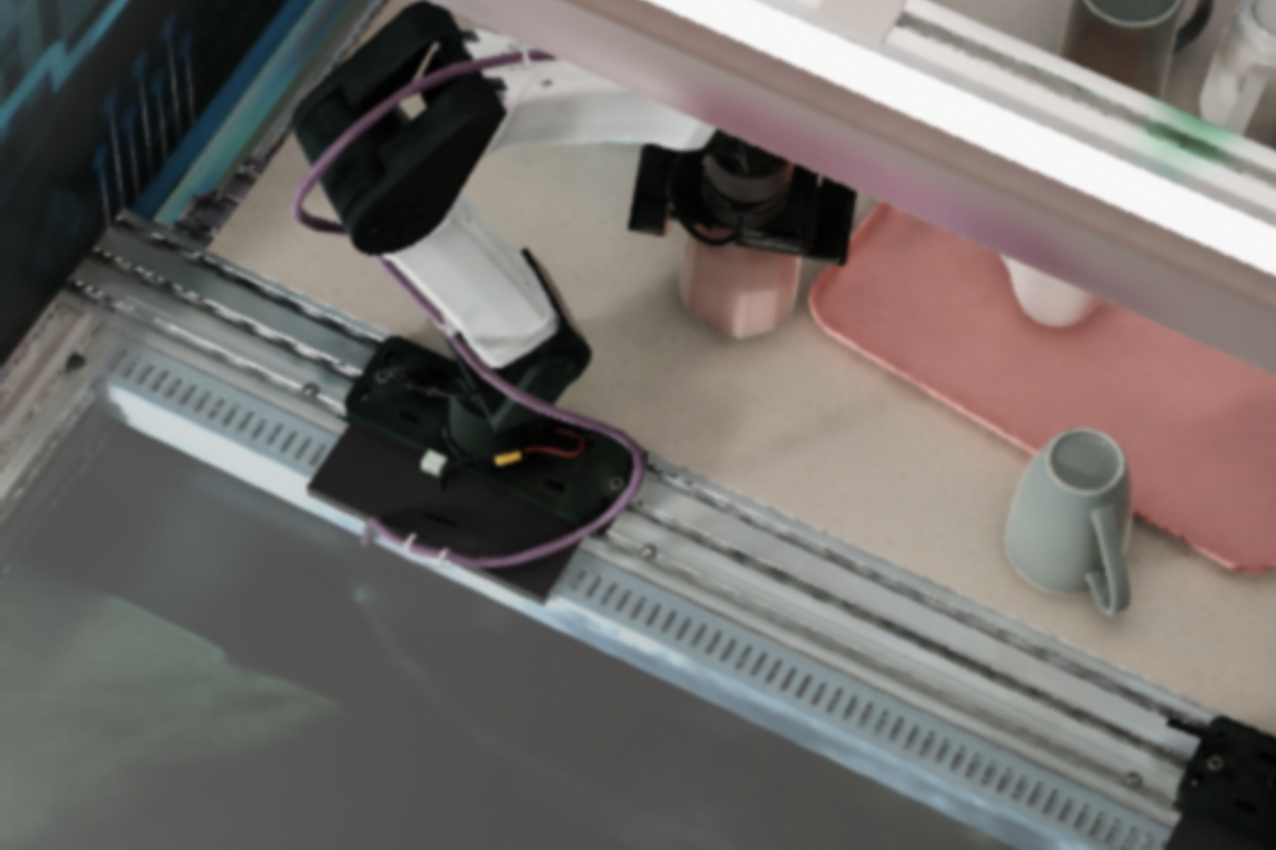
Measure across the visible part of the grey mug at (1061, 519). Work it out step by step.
True size ~ 8.2 cm
Endpoints: (1008, 518), (1131, 522)
Size in pixels = sqrt((1131 - 1008)**2 + (522 - 518)**2) = 123 px
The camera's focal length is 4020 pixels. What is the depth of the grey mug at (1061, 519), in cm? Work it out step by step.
Depth = focal length * true size / size in pixels = 4020 * 8.2 / 123 = 268.0 cm
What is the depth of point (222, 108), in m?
2.87
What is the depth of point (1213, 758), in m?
2.58
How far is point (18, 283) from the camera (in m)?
2.66
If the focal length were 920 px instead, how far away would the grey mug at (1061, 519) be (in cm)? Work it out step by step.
Depth = focal length * true size / size in pixels = 920 * 8.2 / 123 = 61.3 cm
